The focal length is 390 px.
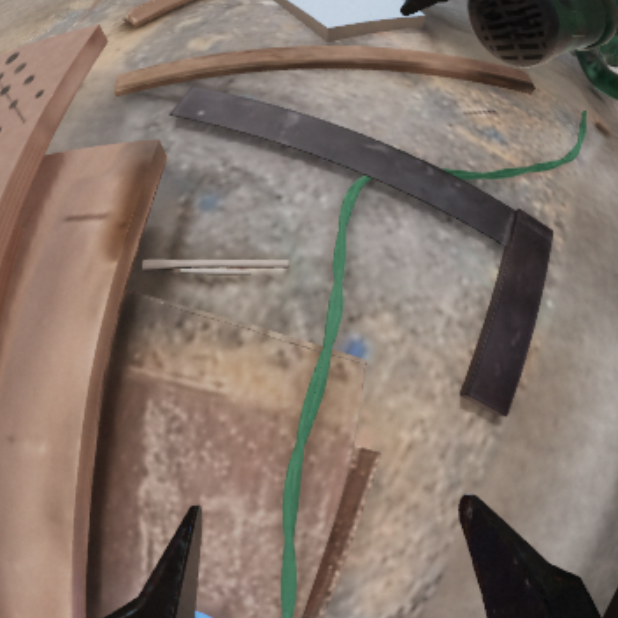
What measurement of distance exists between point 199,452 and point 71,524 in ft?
0.247

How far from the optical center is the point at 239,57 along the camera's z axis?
300mm

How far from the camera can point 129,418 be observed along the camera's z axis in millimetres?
185

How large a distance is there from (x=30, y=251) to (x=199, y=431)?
14.2 cm

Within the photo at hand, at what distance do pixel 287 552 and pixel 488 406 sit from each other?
0.148m

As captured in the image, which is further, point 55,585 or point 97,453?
point 97,453

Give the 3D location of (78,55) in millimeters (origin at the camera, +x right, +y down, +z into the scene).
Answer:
(-135, -173, 187)

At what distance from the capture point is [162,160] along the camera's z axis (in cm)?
20.8

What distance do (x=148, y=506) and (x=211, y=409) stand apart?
0.206ft

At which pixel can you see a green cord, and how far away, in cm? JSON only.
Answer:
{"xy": [336, 315], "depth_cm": 20.3}

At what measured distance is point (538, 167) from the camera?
289 millimetres

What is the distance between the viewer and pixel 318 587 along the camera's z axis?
0.171 metres

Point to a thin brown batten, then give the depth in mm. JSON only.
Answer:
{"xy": [413, 64], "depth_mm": 308}

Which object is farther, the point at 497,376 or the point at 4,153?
the point at 497,376

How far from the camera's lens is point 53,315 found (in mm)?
167

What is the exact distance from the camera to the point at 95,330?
16.2cm

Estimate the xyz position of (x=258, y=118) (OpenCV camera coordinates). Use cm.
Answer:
(-3.3, -14.7, 27.7)

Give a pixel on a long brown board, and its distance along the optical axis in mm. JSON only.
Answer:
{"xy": [71, 318], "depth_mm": 165}

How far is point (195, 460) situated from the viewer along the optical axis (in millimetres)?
181

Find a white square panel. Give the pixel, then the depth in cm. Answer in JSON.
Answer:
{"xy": [336, 18], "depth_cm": 31.2}

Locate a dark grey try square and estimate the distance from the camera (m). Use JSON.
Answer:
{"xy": [518, 281], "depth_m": 0.247}

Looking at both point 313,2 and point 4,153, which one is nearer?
point 4,153
